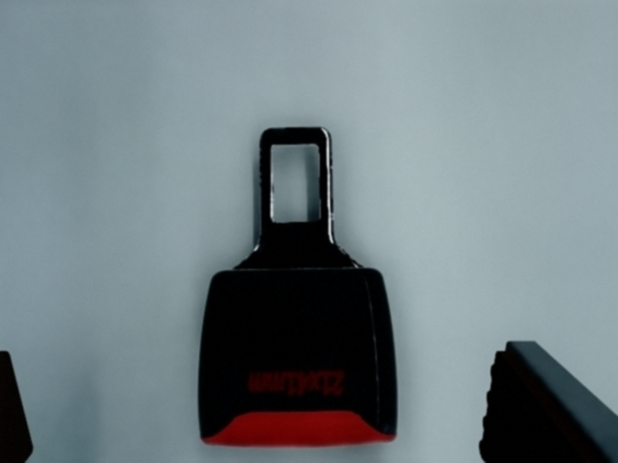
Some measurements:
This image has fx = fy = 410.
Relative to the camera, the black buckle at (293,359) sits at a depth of 0.096 m.
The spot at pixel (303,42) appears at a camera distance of 0.137 m.
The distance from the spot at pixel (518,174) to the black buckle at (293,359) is 0.093 m.
